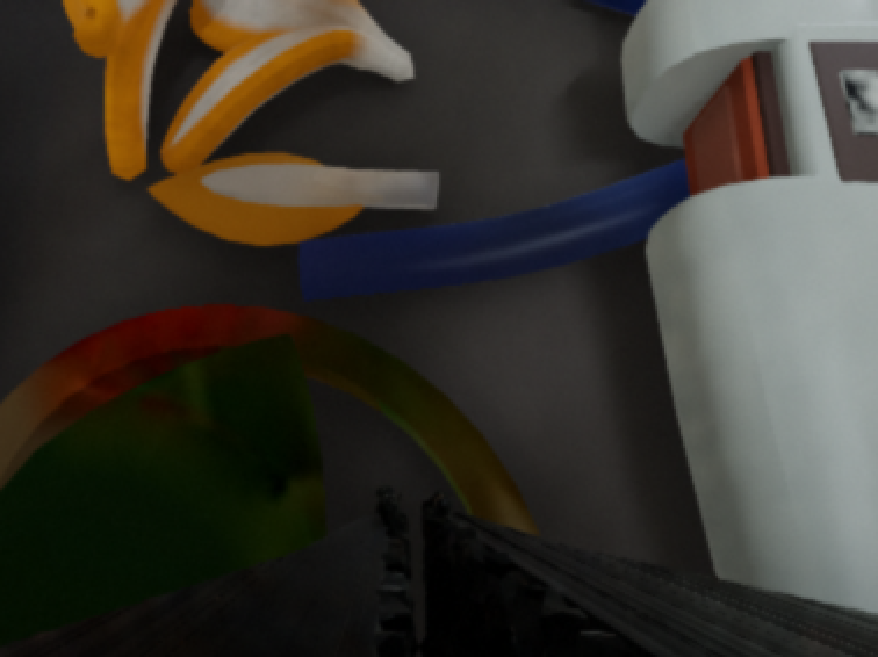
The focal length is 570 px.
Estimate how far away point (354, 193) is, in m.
0.099
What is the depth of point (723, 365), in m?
0.069
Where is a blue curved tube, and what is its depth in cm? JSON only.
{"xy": [572, 217], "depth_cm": 9.5}
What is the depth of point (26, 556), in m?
0.078
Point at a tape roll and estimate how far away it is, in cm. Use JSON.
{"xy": [189, 340], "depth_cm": 8.8}
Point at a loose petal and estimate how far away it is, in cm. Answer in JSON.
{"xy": [235, 203], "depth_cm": 10.3}
